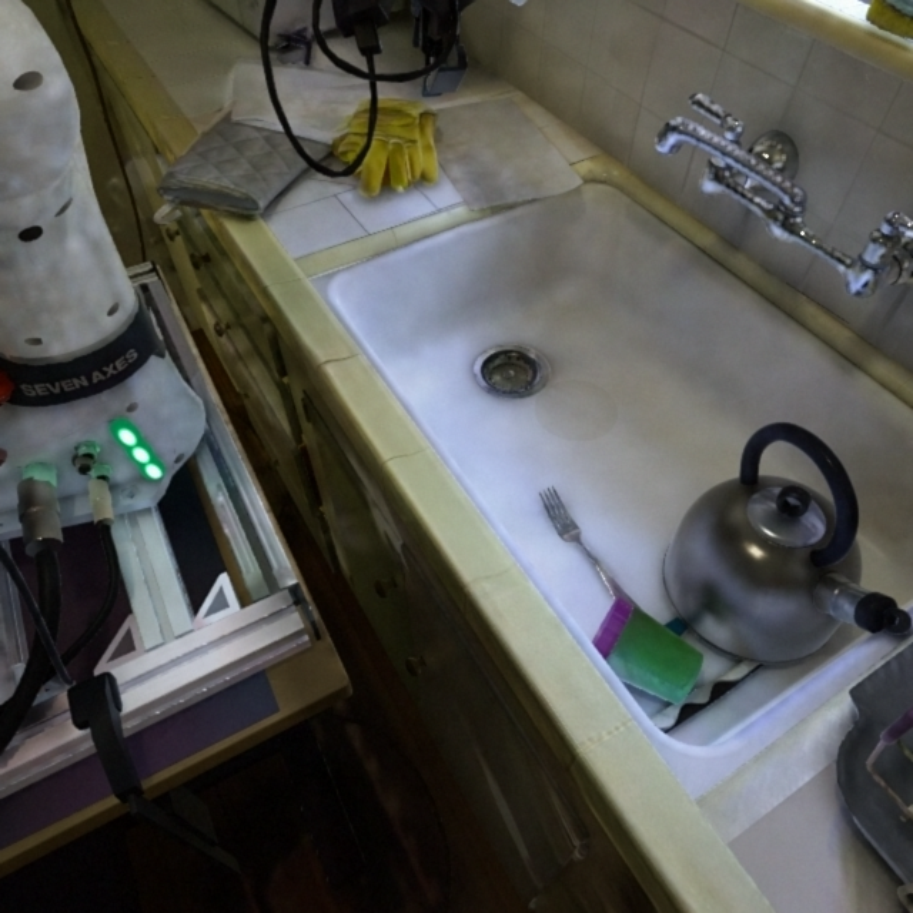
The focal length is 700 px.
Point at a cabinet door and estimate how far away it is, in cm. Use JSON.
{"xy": [457, 723], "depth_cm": 97.4}
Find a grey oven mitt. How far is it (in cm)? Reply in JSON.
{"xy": [224, 147], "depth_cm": 99.9}
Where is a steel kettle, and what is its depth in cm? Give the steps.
Pixel: (791, 622)
Opposite edges: (706, 491), (830, 599)
Size in pixels = √((830 - 706)² + (599 - 491)²) = 164 px
Real size ≈ 16.0 cm
Depth = focal length × real size / size in pixels = 700 × 16.0 / 164 = 68.3 cm
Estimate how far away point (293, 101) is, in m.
1.086
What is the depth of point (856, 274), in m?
0.662
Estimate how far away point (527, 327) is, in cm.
108.4
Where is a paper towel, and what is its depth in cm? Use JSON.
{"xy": [491, 147], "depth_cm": 105.2}
